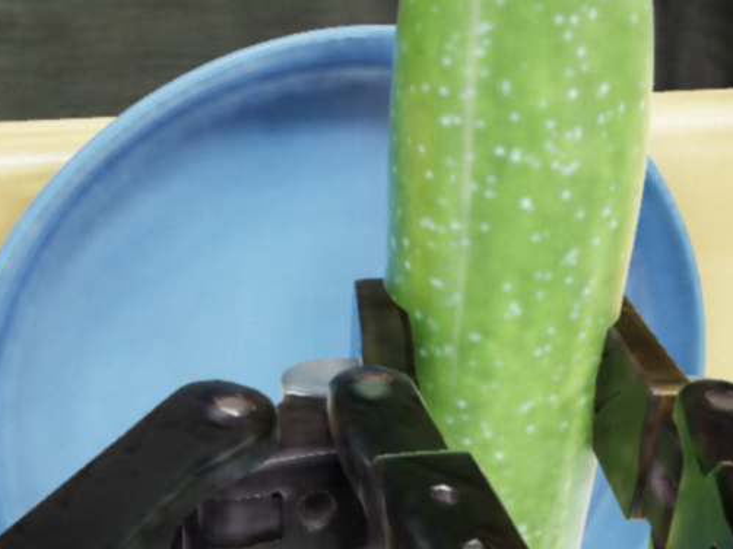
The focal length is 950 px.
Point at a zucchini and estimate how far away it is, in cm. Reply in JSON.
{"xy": [511, 243], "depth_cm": 13.9}
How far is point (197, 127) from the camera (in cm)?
21.0
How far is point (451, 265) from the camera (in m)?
0.14
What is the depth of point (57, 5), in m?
0.91
